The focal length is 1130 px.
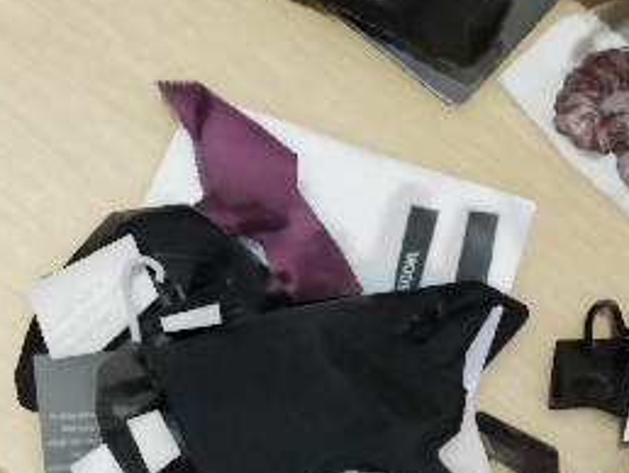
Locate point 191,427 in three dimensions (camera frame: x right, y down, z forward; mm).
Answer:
(-56, 87, 509)

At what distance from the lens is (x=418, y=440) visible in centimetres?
56.4

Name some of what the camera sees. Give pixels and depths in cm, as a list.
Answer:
- dark purple scrunchie (600, 71): 74.6 cm
- dark purple cloth (305, 249): 60.1 cm

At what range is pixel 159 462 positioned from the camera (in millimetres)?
505

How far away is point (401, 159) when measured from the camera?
0.689 metres

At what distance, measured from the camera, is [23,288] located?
571 mm

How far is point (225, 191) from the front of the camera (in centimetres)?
61.8

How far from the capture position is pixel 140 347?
1.761 feet

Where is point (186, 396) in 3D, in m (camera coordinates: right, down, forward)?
(-0.059, 0.073, 0.513)

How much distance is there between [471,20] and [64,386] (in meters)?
0.322

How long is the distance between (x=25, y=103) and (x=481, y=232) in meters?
0.264

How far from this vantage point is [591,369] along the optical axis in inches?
25.15

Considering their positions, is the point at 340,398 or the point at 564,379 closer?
the point at 340,398

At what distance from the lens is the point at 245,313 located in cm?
55.9

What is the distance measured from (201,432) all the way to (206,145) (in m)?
0.182

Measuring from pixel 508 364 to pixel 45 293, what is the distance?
0.263 m

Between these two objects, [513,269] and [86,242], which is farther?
[513,269]
